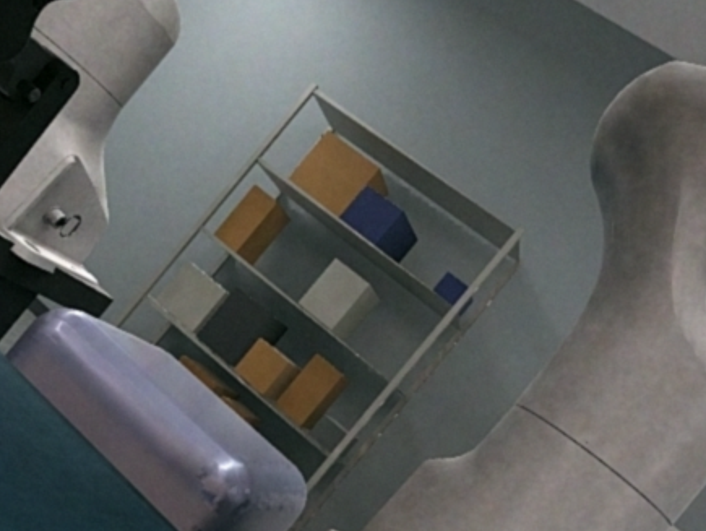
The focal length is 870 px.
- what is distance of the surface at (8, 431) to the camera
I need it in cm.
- Approx. 35.1 cm
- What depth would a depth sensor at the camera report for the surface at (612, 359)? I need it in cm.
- Approx. 48.3 cm
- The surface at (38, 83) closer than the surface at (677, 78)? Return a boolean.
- True
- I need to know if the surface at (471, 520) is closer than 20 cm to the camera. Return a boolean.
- False
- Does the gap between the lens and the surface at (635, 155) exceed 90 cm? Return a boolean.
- False
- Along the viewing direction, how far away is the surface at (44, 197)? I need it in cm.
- Approx. 66.7 cm
